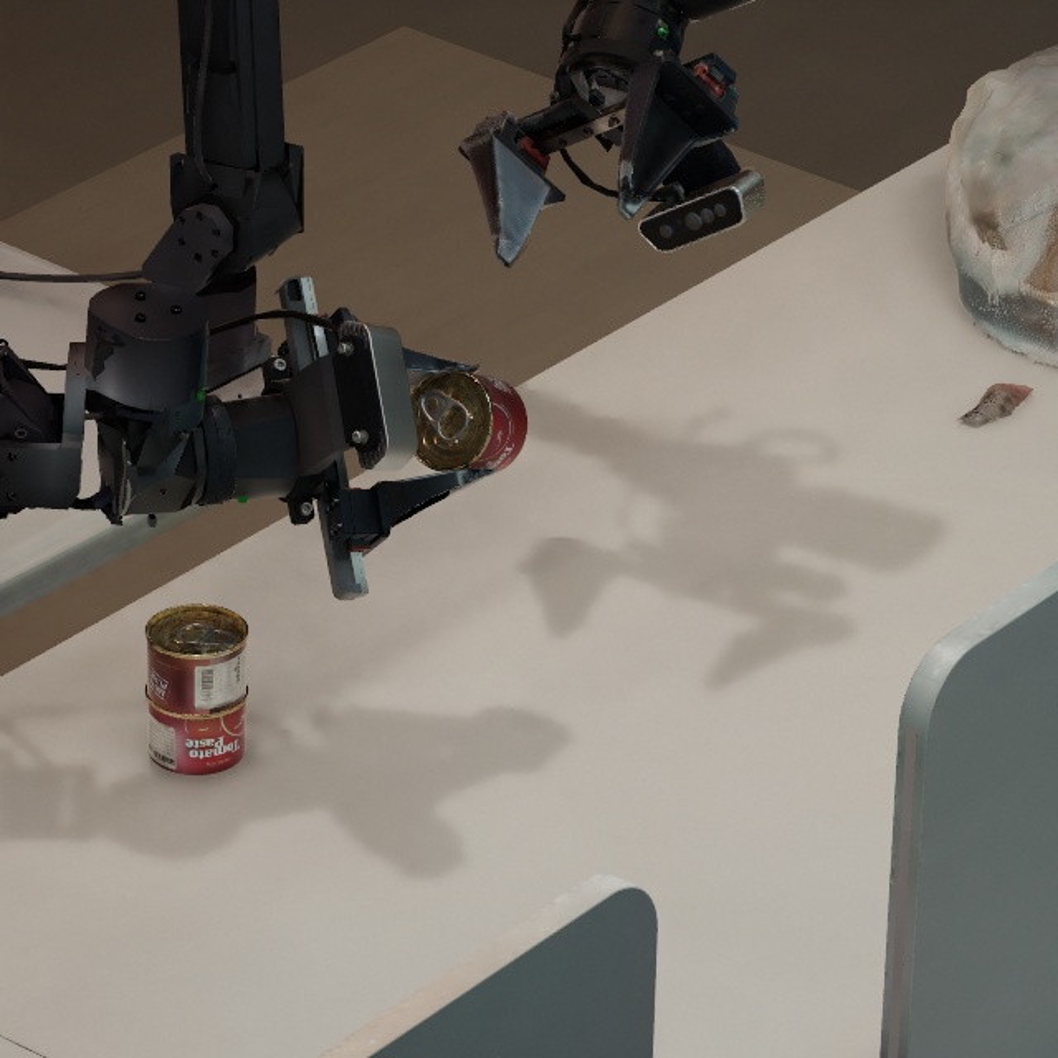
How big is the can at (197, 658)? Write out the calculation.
Actual size ≈ 5.2 cm
Opposite edges: (147, 658), (246, 658)
Apparent size = 246 - 147 = 99 px
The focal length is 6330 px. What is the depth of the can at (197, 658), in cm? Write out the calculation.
Depth = focal length * actual size / apparent size = 6330 * 5.2 / 99 = 332.5 cm
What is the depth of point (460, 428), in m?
3.309
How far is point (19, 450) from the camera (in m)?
3.211
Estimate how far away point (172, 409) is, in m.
3.209
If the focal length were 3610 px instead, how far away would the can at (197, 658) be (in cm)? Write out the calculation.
Depth = focal length * actual size / apparent size = 3610 * 5.2 / 99 = 189.6 cm
